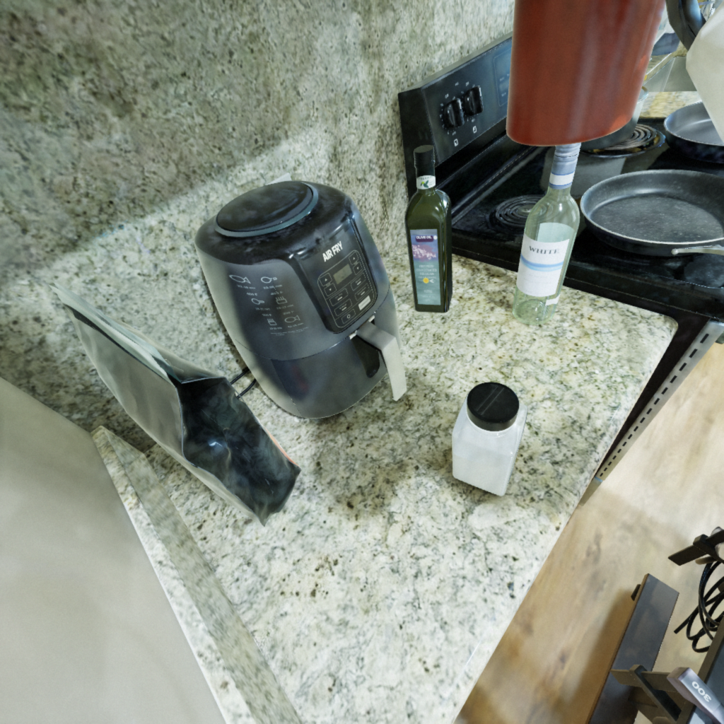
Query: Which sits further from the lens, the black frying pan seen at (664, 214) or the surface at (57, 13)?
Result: black frying pan seen at (664, 214)
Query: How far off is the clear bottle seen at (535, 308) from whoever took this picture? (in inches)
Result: 24.6
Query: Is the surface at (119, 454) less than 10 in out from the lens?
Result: No
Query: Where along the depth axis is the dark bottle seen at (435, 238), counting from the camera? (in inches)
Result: 23.6
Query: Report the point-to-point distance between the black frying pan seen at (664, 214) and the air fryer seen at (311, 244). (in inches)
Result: 29.2
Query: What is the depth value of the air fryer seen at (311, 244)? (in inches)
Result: 16.0
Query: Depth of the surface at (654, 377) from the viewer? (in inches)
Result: 27.7
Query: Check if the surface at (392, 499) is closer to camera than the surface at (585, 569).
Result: Yes
